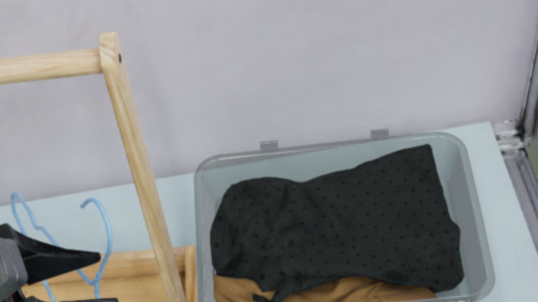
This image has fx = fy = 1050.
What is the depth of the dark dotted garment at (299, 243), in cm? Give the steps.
True span ≈ 36.2 cm
Endpoints: (212, 261), (449, 214)
Span in the image = √((449 − 212)² + (261 − 214)²) = 242 px
Distance = focal length × true span ÷ span in the image = 1050 × 36.2 ÷ 242 = 157.1 cm
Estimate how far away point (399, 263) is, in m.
1.520
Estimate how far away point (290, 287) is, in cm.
149.3
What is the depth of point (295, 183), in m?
1.594
